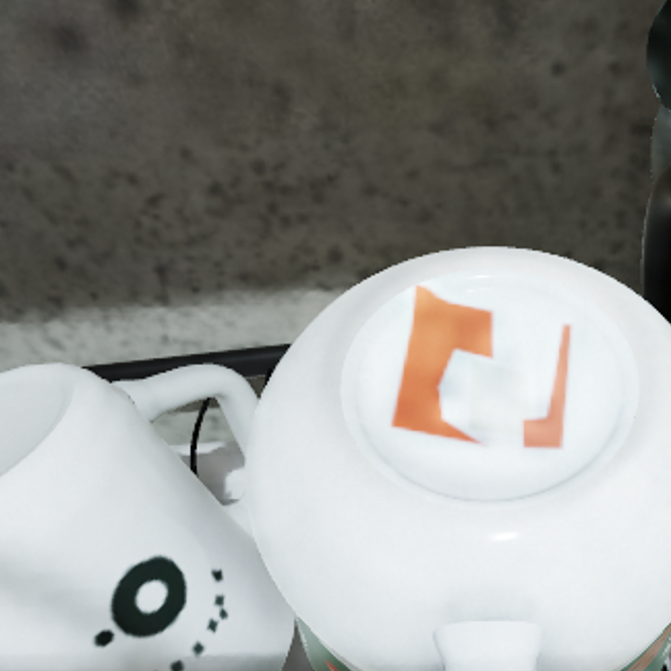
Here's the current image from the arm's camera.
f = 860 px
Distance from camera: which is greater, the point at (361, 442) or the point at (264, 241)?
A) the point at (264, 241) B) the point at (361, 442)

A

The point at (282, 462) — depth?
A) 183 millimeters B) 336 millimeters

A

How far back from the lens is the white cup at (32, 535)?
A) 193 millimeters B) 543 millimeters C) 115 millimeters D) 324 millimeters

A

